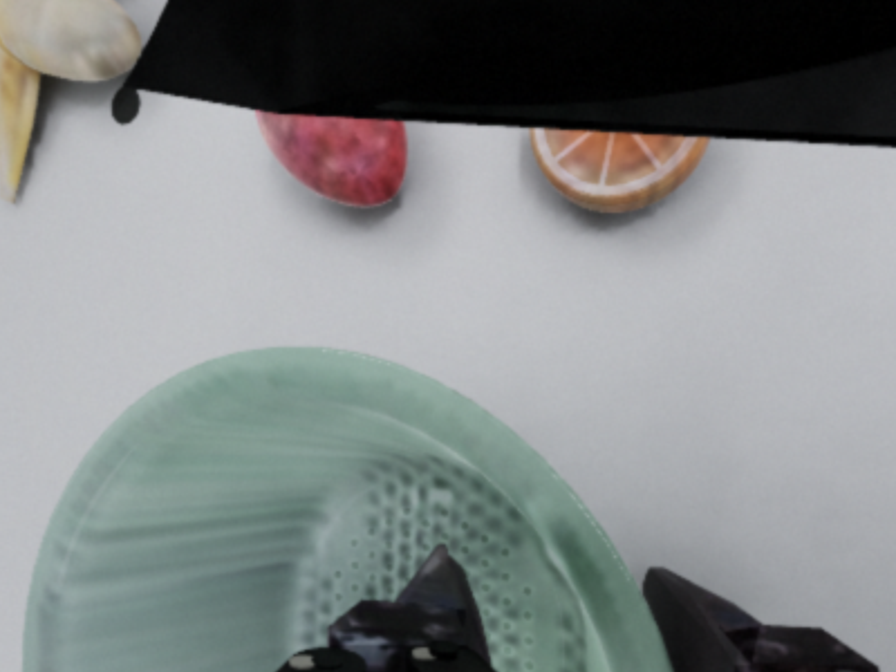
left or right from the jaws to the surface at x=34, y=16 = Left.
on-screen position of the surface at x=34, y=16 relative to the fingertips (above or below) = Above.
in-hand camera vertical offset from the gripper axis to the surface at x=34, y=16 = 20.5 centimetres up.
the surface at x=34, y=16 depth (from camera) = 28.1 centimetres.
